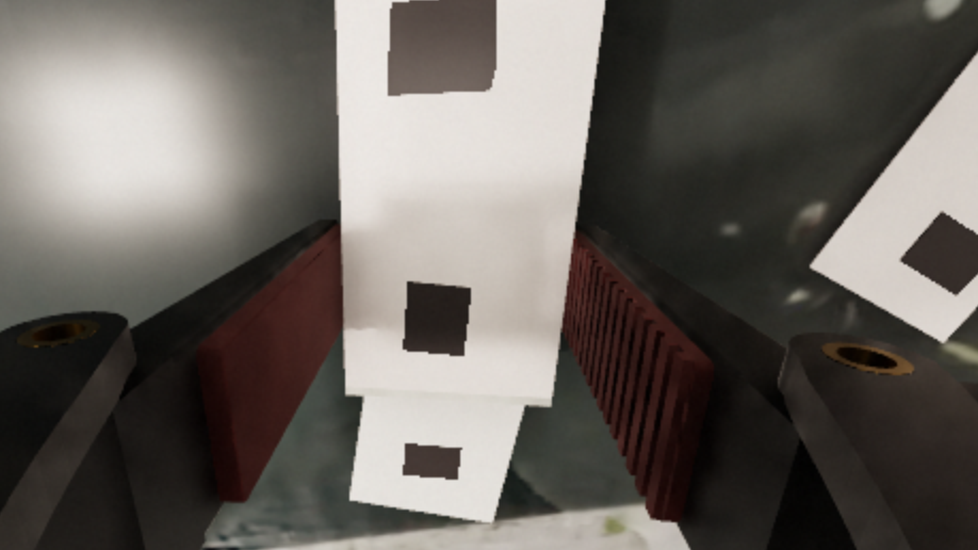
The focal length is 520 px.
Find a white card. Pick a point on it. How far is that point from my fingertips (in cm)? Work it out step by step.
Where the fingertips would meet: at (455, 268), depth ≈ 12.4 cm
White card: at (435, 62), depth ≈ 9.8 cm
Forward = object depth - fingertip depth = 9.8 - 12.4 = -2.6 cm
Right of the fingertips ≈ -0.5 cm
Down from the fingertips ≈ -3.7 cm
Total distance = √(forward² + right² + down²) = √((-2.6)² + (-0.5)² + (-3.7)²) = 4.5 cm
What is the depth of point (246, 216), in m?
0.145
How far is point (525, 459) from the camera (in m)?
0.172
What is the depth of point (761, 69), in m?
0.128
